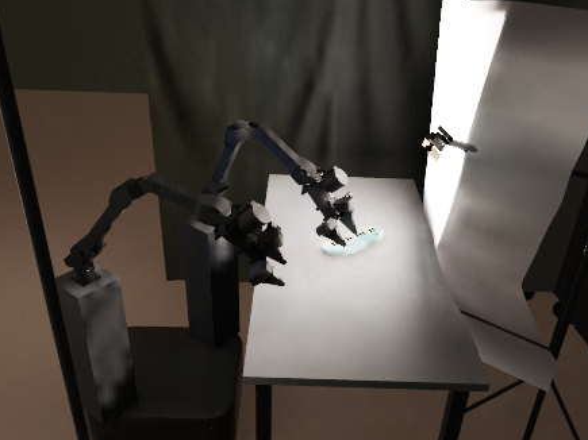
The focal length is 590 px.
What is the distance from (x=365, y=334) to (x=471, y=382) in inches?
11.61

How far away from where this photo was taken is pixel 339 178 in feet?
5.843

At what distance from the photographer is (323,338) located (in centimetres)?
153.8

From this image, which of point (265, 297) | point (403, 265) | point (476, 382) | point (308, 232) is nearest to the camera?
point (476, 382)

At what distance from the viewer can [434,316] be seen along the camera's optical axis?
1634 mm

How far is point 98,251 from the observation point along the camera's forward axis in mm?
1665

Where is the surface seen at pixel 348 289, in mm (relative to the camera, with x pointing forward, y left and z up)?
(1739, -159, -204)

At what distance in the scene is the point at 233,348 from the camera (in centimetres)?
225.8

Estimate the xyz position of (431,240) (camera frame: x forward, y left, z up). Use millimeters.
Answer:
(2009, -467, -71)

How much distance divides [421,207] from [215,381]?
3.252ft

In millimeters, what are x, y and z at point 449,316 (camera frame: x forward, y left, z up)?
(1636, -432, -268)

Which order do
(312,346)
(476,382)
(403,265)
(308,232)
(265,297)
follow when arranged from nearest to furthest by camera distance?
(476,382), (312,346), (265,297), (403,265), (308,232)

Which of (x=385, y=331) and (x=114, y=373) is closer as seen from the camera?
(x=385, y=331)

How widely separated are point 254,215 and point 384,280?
549mm

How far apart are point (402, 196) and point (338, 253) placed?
540 mm

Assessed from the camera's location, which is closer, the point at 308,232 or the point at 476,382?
the point at 476,382

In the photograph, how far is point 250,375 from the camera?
4.610 ft

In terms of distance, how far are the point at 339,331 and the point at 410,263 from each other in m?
0.426

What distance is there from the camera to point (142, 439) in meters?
1.990

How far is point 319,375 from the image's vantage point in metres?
1.411

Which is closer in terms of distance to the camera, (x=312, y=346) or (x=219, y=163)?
(x=312, y=346)

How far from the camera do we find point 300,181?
5.976 feet

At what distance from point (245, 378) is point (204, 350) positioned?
87.8 centimetres
